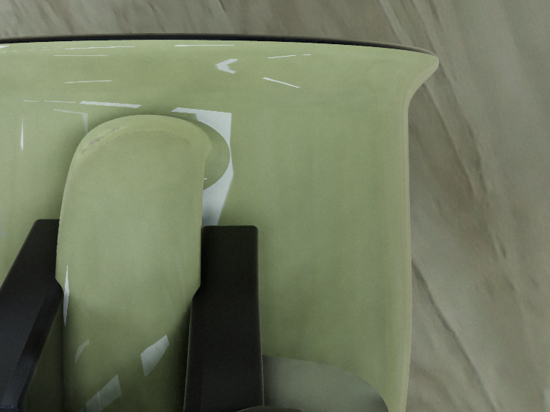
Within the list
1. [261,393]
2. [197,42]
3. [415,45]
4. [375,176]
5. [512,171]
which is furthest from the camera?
[512,171]

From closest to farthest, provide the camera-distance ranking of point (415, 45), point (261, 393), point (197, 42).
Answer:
point (261, 393) < point (197, 42) < point (415, 45)

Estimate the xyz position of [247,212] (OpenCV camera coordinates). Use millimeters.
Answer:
(-4, 1, 122)

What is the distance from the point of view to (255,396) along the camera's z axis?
0.07 meters

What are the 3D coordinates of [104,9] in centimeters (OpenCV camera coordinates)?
(-4.4, -5.1, 21.7)

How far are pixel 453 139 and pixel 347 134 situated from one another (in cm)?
11.8

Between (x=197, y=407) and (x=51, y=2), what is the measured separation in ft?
0.55

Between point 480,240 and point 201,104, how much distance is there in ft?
0.53

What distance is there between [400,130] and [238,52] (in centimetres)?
4.1

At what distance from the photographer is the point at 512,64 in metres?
0.23

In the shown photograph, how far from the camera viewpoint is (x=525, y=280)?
27.2 centimetres

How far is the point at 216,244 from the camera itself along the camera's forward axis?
9.8 centimetres

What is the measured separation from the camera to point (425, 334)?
28.4 cm

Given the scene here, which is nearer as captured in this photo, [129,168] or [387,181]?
[129,168]

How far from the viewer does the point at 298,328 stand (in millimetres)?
127

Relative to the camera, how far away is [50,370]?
82 mm

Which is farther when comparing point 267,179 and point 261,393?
point 267,179

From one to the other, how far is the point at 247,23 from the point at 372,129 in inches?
3.71

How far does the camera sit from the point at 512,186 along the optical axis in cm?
25.1

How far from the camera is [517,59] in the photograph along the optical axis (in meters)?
0.23

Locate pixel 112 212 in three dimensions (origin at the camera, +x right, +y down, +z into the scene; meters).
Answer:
(-0.017, 0.001, 0.089)

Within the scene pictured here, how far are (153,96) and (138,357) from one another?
0.04 metres
